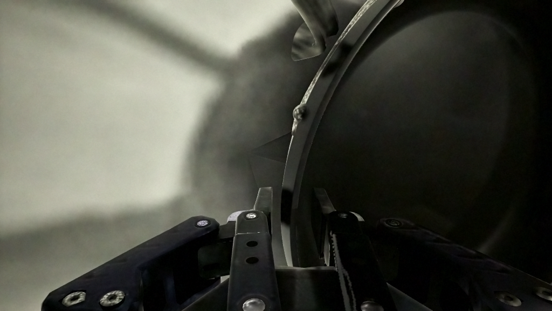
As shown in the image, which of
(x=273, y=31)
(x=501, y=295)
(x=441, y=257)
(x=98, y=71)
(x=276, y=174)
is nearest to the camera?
(x=501, y=295)

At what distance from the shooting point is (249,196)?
8.10 inches

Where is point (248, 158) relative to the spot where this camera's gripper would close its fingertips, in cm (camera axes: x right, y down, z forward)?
(-2.6, -2.5, 2.8)

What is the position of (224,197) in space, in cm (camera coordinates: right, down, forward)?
(-3.3, 2.7, 20.0)

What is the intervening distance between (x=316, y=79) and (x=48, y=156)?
0.14 metres

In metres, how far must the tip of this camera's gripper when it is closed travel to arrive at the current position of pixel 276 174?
0.04

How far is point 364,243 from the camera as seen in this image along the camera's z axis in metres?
0.09

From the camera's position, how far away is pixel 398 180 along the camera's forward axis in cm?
22.1

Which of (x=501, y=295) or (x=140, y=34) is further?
(x=140, y=34)

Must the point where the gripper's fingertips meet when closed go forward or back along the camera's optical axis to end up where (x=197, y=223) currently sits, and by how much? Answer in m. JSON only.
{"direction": "back", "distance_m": 0.053}

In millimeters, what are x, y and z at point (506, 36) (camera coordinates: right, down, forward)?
(160, -82, 214)

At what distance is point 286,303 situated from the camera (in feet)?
0.26

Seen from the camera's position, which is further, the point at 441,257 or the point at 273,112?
the point at 273,112

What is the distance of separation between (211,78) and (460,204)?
21.8 cm

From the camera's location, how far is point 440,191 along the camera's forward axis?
0.24 m

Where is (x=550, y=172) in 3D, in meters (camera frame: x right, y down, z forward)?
(0.234, 0.014, 0.262)

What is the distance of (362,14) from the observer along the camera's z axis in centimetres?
14.4

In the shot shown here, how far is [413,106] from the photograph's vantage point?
0.674ft

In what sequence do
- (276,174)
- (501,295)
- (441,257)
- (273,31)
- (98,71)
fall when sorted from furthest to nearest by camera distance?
(276,174)
(273,31)
(98,71)
(441,257)
(501,295)

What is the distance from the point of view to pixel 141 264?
9.1 cm

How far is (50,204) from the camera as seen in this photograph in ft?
0.55

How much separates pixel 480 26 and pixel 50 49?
253 millimetres

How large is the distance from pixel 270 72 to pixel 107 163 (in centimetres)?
10.7

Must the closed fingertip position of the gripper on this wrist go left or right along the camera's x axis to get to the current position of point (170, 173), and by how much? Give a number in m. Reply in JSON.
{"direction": "left", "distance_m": 0.072}

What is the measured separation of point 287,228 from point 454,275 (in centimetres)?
7.6

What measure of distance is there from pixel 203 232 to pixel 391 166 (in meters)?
0.15
